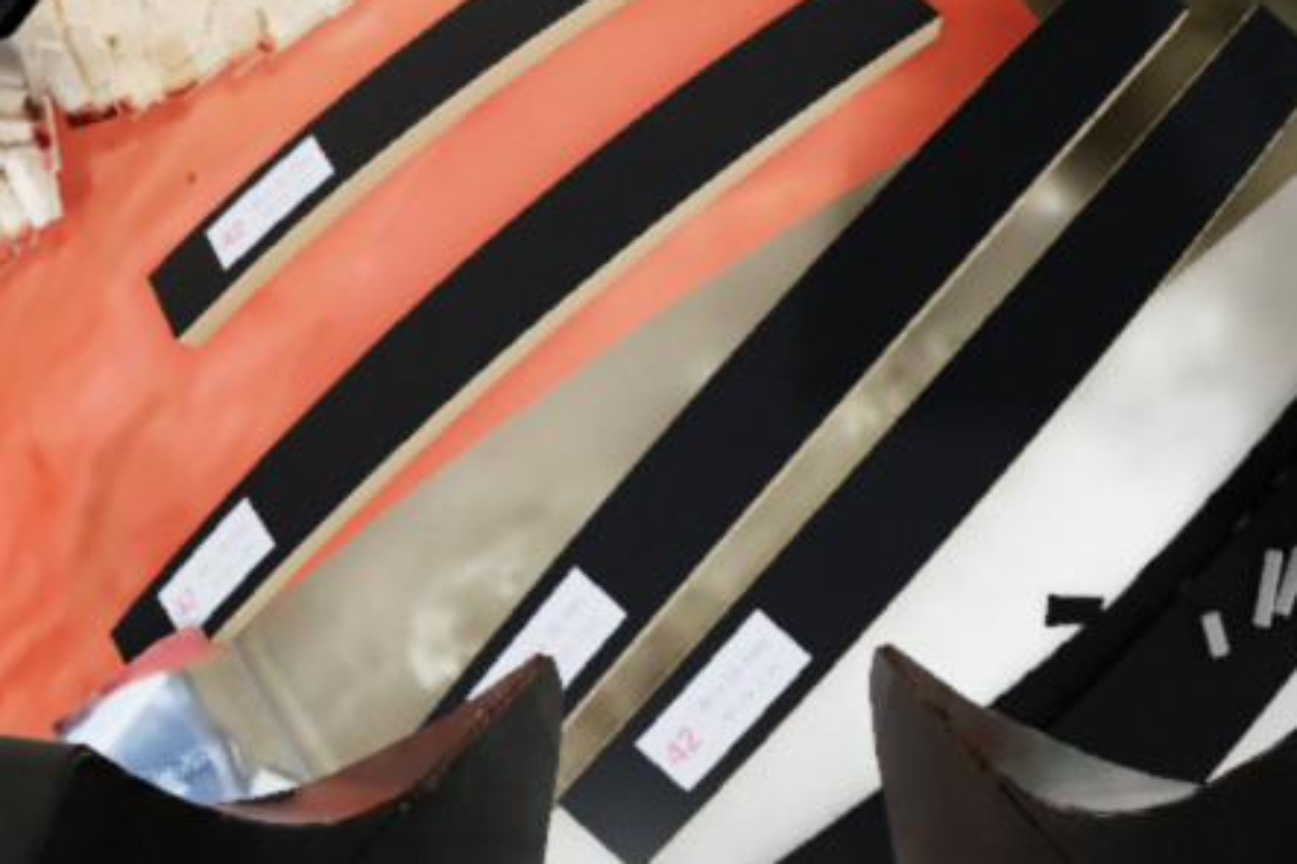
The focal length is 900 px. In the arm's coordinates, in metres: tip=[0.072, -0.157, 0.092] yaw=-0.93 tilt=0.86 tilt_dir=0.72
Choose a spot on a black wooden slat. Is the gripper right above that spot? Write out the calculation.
Black wooden slat: at (1014, 376)
Going straight down, the gripper lands at: (766, 602)
Error right in the image ≈ 0.086 m
Error up in the image ≈ 0.075 m
Image right, in the arm's axes = (cos(yaw), sin(yaw)) = (cos(-0.93), sin(-0.93)) = (0.598, -0.802)
Image up, in the arm's axes = (-sin(yaw), cos(yaw)) = (0.802, 0.598)
Move = error right × image right + error up × image up = 0.086 × (0.598, -0.802) + 0.075 × (0.802, 0.598) = (0.112, -0.024) m
New position = tip + move = (0.072, -0.157) + (0.112, -0.024) = (0.184, -0.181) m
Length of the move = √(0.112² + (-0.024)²) = 0.115 m
Lined up (within 0.02 m)? 0.115 ≥ 0.02, so no
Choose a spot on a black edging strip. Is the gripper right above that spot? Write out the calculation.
Black edging strip: at (1149, 698)
Going straight down, the gripper lands at: (766, 602)
Error right in the image ≈ 0.132 m
Error up in the image ≈ -0.036 m
Image right, in the arm's axes = (cos(yaw), sin(yaw)) = (cos(-0.93), sin(-0.93)) = (0.598, -0.802)
Image up, in the arm's axes = (-sin(yaw), cos(yaw)) = (0.802, 0.598)
Move = error right × image right + error up × image up = 0.132 × (0.598, -0.802) + (-0.036) × (0.802, 0.598) = (0.050, -0.127) m
New position = tip + move = (0.072, -0.157) + (0.050, -0.127) = (0.122, -0.284) m
Length of the move = √(0.050² + (-0.127)²) = 0.136 m
Lined up (within 0.02 m)? 0.136 ≥ 0.02, so no
